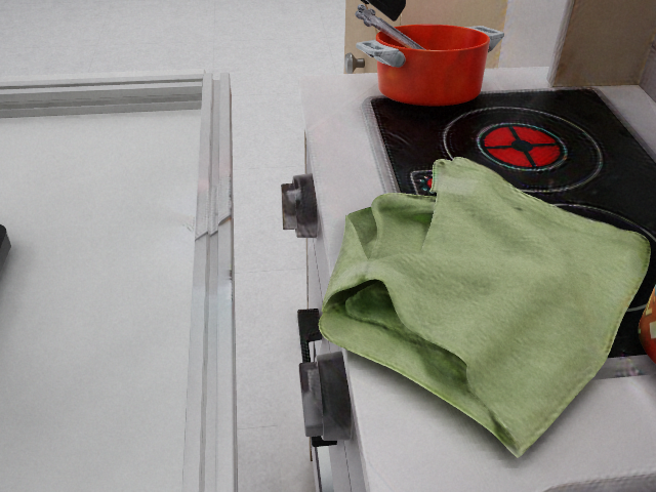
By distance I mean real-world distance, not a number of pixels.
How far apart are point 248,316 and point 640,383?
2.578 ft

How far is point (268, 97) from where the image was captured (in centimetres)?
157.8

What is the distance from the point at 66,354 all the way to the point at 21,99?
0.242 m

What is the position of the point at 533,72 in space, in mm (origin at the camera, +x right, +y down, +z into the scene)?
(173, -146, 561)

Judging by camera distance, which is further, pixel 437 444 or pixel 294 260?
pixel 294 260

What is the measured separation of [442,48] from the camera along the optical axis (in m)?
0.538

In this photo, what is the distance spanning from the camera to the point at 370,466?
11.18 inches

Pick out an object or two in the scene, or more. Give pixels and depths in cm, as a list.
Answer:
- red-orange container [411, 69]: 47.4 cm
- grey spoon [362, 11]: 50.5 cm
- stove knob [299, 189]: 48.7 cm
- green cloth [534, 294]: 33.1 cm

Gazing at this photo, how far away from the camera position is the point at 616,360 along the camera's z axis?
31.9 cm

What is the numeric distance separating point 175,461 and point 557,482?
16.1 cm

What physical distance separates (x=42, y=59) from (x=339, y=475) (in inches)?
62.49

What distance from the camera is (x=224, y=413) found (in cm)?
28.1

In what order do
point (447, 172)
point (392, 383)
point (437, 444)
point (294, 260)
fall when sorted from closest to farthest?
1. point (437, 444)
2. point (392, 383)
3. point (447, 172)
4. point (294, 260)

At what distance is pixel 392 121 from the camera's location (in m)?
0.484

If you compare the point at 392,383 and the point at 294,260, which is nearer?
the point at 392,383

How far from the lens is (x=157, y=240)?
395 mm

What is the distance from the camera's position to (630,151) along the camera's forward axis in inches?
18.02

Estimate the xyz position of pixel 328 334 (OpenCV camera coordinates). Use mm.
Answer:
(0, 44, 330)
